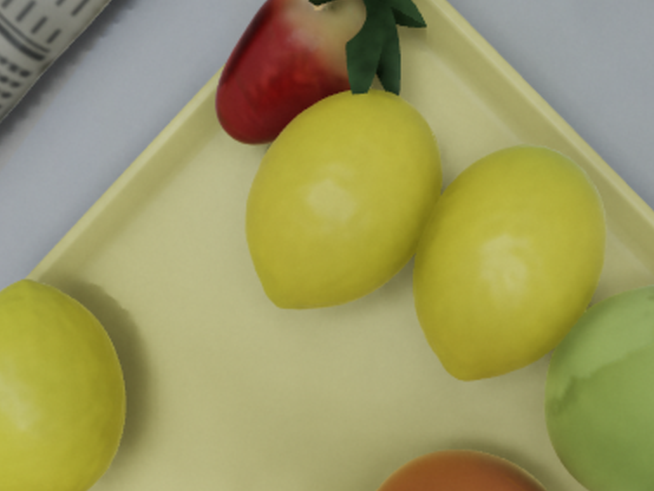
Judging by eye, the yellow lemon seen at (540, 212) is 7.9 inches from the camera.
Side to side, the width of the yellow lemon seen at (540, 212) is about 2.8 inches.
